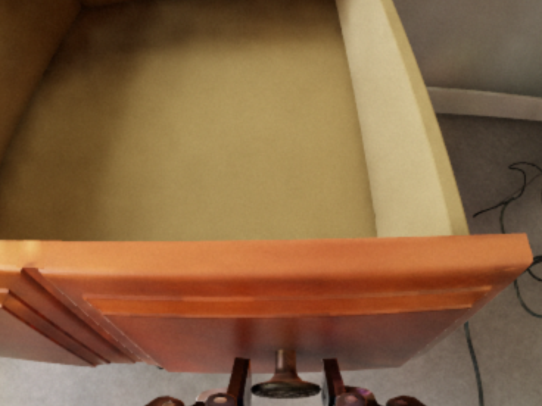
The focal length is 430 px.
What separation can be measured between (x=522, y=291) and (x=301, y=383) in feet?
3.030

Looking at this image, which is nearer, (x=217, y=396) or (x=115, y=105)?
(x=217, y=396)

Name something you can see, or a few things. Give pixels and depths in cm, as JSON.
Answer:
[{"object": "drawer", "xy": [177, 233], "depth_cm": 28.2}]

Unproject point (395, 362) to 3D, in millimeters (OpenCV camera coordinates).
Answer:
(69, 88, 217)

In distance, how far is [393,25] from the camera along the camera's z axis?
231 mm

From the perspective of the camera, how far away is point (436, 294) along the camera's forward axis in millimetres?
141

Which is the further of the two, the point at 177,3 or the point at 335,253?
the point at 177,3

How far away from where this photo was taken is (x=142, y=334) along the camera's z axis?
0.165 m

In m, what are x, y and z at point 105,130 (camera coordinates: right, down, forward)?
(-0.140, -0.063, 0.339)

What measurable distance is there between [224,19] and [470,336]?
0.788 meters

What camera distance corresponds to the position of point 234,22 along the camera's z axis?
1.383 ft

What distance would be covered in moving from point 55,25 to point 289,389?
1.448ft

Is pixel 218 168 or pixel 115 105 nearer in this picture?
pixel 218 168

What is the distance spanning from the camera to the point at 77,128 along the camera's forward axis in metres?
0.342

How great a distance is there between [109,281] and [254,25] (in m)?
0.353

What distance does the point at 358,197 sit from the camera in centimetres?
29.5

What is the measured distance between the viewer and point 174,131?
0.334 m

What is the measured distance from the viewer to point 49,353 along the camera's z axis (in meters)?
0.208
